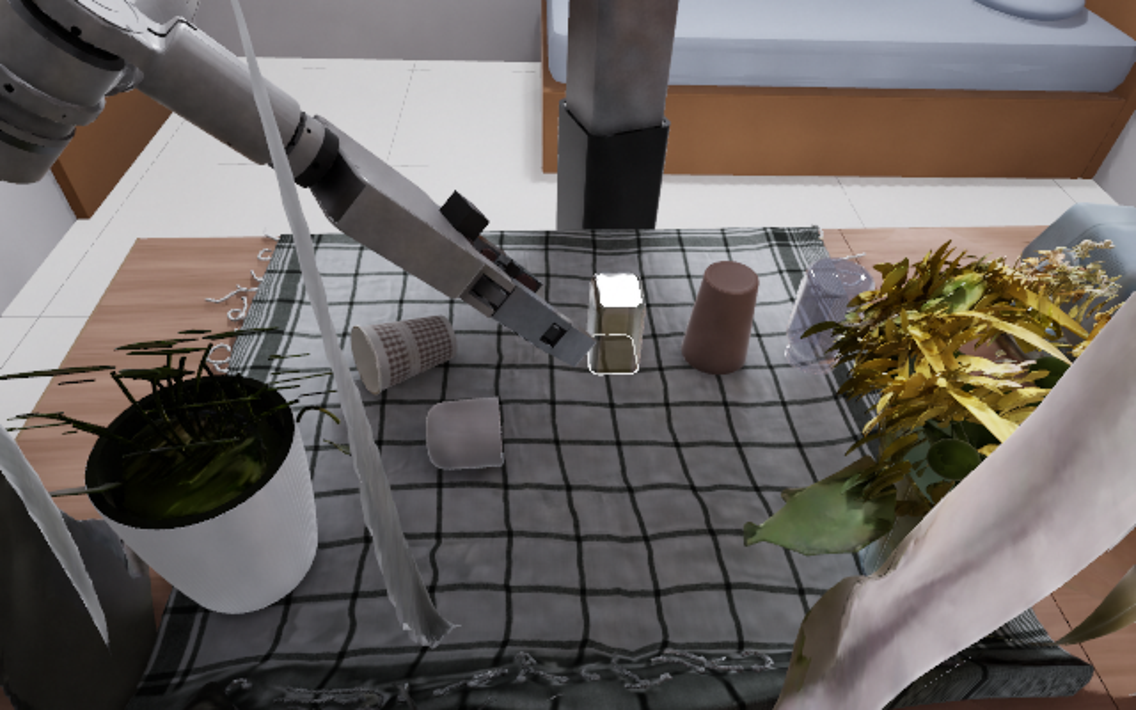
Side to side, the width of the patterned paper cup seen at 382,345 is about six centimetres.
The real width of the reddish-brown cup seen at 709,323 is roughly seven centimetres.
Between the pale cloth strip seen at 1048,533 and the reddish-brown cup seen at 709,323, the object deeper in the scene is the reddish-brown cup.
